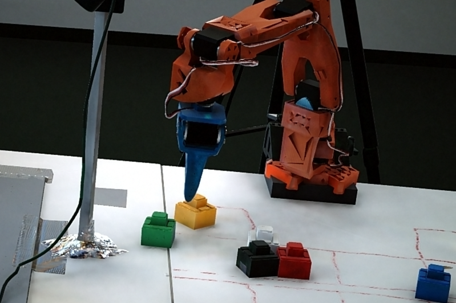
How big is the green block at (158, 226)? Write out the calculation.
Actual size ≈ 3.7 cm
Opposite edges: (156, 247), (160, 211)
Apparent size = √((160 - 156)² + (247 - 211)²) = 36 px
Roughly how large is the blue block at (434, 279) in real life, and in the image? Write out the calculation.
Actual size ≈ 3.7 cm
Opposite edges: (430, 301), (437, 264)
Apparent size = √((437 - 430)² + (301 - 264)²) = 38 px
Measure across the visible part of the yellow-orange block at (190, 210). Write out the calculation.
Actual size ≈ 4.5 cm
Opposite edges: (175, 209), (216, 214)
Apparent size = √((216 - 175)² + (214 - 209)²) = 41 px
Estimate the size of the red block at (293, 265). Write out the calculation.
Actual size ≈ 3.7 cm
Opposite edges: (292, 278), (295, 242)
Apparent size = √((295 - 292)² + (278 - 242)²) = 36 px
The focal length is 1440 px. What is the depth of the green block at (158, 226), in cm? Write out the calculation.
Distance from the camera = focal length · actual size / apparent size = 1440 · 3.7 / 36 = 148.0 cm
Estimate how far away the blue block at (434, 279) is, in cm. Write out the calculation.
Distance from the camera = focal length · actual size / apparent size = 1440 · 3.7 / 38 = 140.2 cm
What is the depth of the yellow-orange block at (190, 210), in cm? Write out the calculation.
Distance from the camera = focal length · actual size / apparent size = 1440 · 4.5 / 41 = 158.0 cm
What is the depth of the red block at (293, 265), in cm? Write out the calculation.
Distance from the camera = focal length · actual size / apparent size = 1440 · 3.7 / 36 = 148.0 cm
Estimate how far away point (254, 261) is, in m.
1.44
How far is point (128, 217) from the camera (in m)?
1.57
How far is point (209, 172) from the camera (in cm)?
173.6
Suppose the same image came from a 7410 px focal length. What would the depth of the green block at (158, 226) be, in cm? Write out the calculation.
Distance from the camera = focal length · actual size / apparent size = 7410 · 3.7 / 36 = 761.6 cm
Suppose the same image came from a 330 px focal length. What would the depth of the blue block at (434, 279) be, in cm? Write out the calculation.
Distance from the camera = focal length · actual size / apparent size = 330 · 3.7 / 38 = 32.1 cm
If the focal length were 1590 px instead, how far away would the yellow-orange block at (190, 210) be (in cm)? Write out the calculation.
Distance from the camera = focal length · actual size / apparent size = 1590 · 4.5 / 41 = 174.5 cm
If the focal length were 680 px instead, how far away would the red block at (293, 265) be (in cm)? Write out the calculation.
Distance from the camera = focal length · actual size / apparent size = 680 · 3.7 / 36 = 69.9 cm
